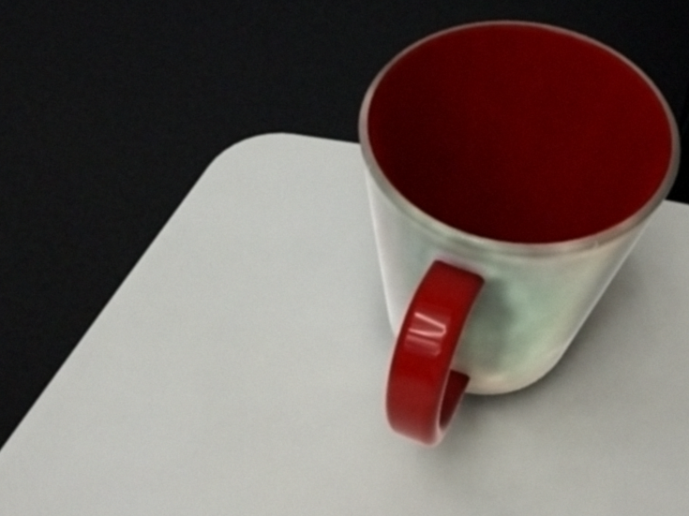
* **the white mug width across:** 79 mm
* **the white mug real-world length:** 122 mm
* **measured depth of the white mug:** 197 mm
